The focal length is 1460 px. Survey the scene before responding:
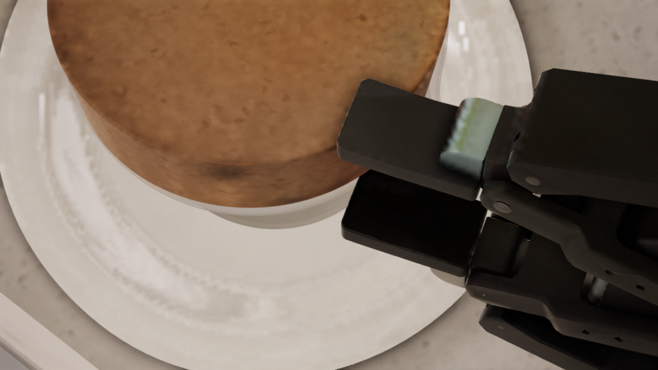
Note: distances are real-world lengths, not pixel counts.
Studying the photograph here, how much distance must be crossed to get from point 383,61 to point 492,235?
0.059m

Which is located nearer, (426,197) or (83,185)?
(426,197)

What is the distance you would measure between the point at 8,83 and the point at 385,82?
0.905 ft

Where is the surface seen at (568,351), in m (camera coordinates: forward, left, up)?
(0.419, -0.069, -0.048)

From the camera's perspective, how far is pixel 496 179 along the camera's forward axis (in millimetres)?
356

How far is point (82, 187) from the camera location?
0.621m

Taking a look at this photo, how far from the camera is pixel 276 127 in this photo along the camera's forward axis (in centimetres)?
38.1

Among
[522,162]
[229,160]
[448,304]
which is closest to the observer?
[522,162]

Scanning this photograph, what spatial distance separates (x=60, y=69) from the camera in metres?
0.623

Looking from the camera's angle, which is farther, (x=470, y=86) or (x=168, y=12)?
(x=470, y=86)

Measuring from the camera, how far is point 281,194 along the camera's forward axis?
1.301 feet

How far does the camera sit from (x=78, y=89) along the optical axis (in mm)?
386

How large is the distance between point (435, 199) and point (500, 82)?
0.219 m

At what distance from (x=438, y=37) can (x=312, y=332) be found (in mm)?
242

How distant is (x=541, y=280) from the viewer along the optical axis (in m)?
0.396

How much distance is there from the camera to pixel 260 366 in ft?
1.997

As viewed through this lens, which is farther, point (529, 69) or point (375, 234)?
point (529, 69)

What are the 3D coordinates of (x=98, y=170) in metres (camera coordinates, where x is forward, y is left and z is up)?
(0.627, 0.099, 0.006)

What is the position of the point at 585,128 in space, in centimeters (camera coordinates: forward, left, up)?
(33.1, -5.8, 1.3)

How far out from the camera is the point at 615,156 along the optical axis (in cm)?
32.4

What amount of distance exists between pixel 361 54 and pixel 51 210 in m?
0.258

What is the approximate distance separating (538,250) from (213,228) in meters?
0.249

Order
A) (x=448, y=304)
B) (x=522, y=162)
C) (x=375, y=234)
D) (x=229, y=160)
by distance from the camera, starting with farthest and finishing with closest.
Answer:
(x=448, y=304) → (x=375, y=234) → (x=229, y=160) → (x=522, y=162)
